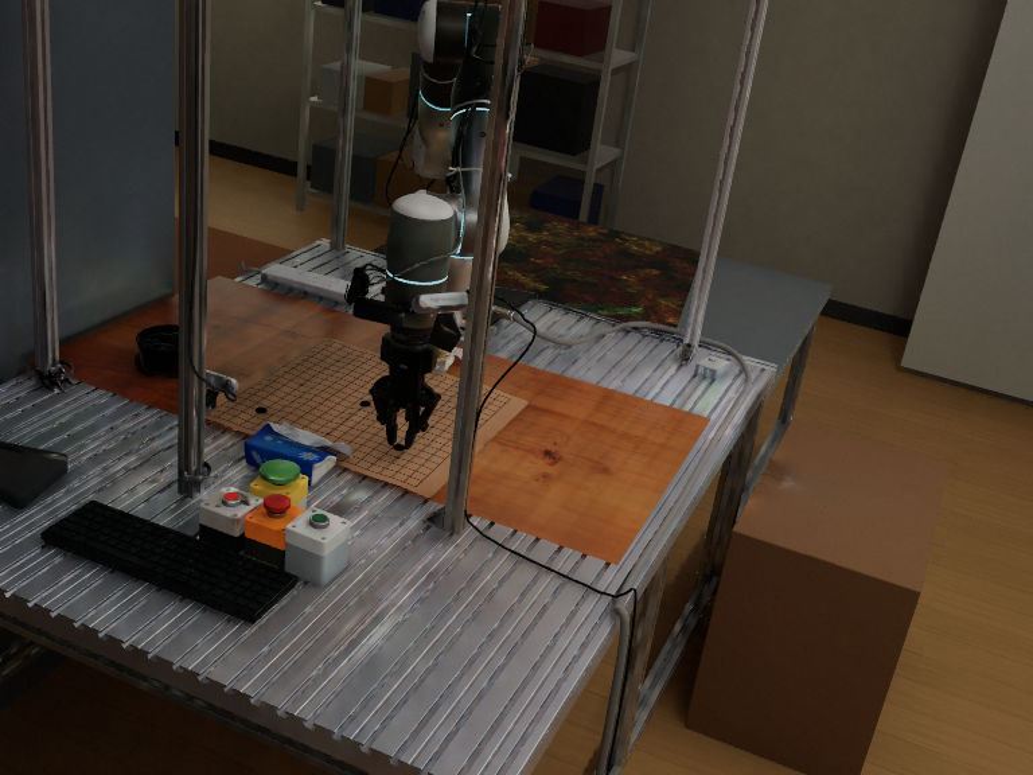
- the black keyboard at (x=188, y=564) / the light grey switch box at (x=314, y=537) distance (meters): 0.18
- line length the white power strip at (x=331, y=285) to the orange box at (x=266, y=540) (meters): 1.06
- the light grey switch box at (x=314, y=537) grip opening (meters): 0.09
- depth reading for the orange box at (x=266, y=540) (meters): 1.73
